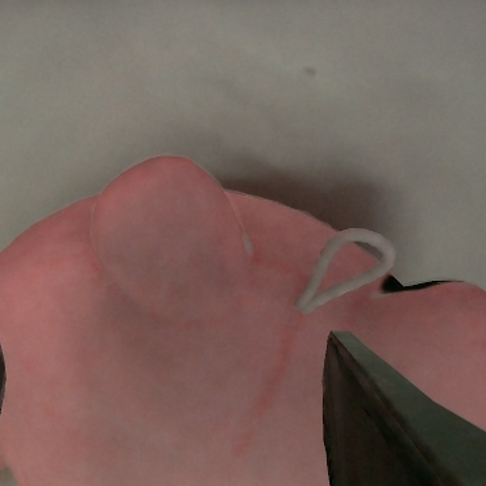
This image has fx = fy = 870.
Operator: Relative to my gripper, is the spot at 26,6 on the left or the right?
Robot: left
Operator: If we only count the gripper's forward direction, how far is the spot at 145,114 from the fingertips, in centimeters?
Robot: 8.7
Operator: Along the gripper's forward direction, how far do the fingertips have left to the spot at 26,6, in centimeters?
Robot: 9.7
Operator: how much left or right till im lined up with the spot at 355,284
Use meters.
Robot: right 0.036
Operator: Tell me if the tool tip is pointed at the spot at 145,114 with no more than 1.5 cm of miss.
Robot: No.
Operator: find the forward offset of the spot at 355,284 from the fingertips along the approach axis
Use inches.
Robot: 0.7
